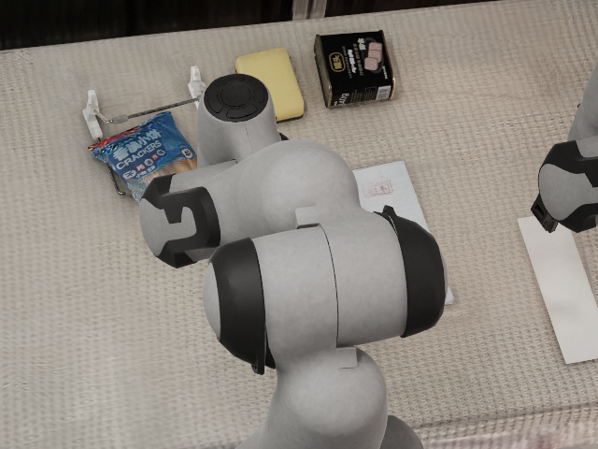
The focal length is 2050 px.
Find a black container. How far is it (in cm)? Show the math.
Position in the image: (362, 77)
Endpoints: (317, 72), (390, 61)
Size in pixels = sqrt((390 - 317)^2 + (72 - 61)^2) = 74 px
Physical size: about 10.1 cm
Distance from the camera = focal length * physical size / size in pixels = 2050 * 10.1 / 74 = 279.8 cm
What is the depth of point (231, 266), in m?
1.788
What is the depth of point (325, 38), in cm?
269.2
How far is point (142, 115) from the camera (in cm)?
254.8
